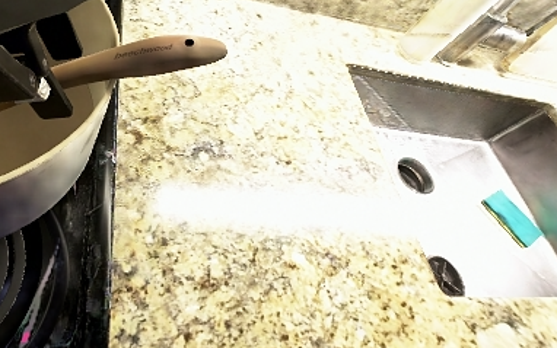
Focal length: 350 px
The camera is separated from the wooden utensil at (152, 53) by 7 inches.
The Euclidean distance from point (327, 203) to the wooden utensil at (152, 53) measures 13 inches.
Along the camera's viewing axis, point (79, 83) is 8 inches out.
